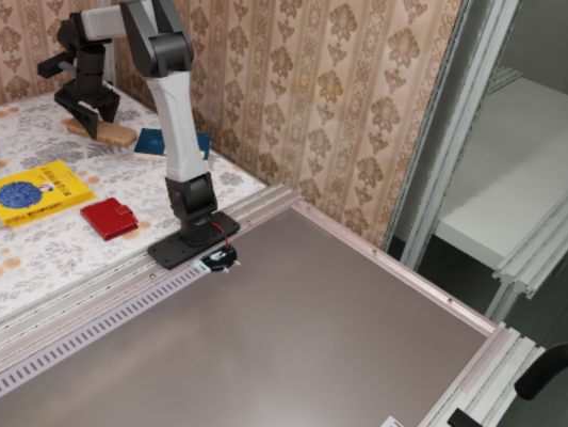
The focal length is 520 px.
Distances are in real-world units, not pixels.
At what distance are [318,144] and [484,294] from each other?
1361 mm

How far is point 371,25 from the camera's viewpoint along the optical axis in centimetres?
96.5

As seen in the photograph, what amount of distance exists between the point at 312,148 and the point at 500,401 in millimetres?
630

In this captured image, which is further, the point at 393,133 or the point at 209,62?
the point at 209,62

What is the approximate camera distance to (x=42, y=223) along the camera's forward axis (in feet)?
3.491

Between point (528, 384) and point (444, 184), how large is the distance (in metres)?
0.580

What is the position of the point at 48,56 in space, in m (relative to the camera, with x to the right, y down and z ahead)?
(-0.673, -0.449, 1.480)

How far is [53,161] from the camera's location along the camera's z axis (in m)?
1.237

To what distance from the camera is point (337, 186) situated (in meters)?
1.182

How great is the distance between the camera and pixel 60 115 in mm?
1406

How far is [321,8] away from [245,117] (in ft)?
1.198

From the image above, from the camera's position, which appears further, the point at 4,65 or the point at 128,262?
the point at 4,65

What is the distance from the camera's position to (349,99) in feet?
3.497

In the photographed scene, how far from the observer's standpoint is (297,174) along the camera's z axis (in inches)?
49.40

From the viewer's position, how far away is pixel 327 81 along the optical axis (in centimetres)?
108.5

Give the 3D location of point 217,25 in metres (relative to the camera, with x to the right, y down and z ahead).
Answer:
(-0.158, -0.449, 1.243)

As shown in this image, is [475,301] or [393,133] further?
[475,301]
